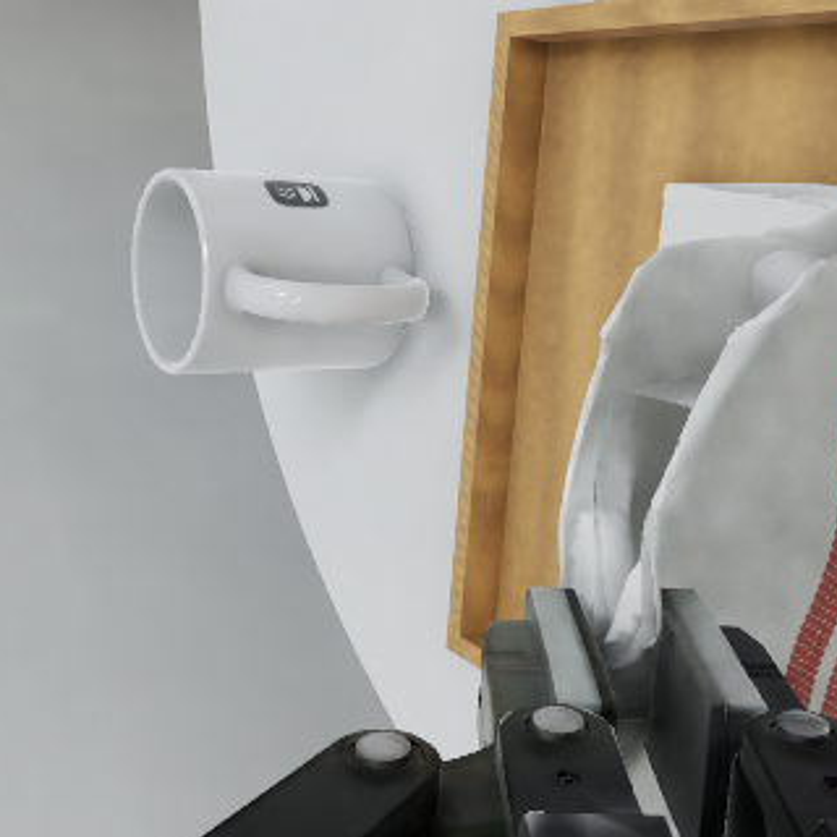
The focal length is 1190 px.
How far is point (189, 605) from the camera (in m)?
0.850
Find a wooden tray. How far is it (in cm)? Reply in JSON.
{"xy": [513, 111], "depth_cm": 40.6}
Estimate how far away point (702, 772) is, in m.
0.135
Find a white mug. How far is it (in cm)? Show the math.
Pixel: (330, 247)
Opposite edges: (131, 270), (415, 270)
Size in the image = 415 - 131 = 284 px
Physical size ≈ 12.3 cm
Depth = focal length · physical size / size in the image = 1190 · 12.3 / 284 = 51.5 cm
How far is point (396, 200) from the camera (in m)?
0.505
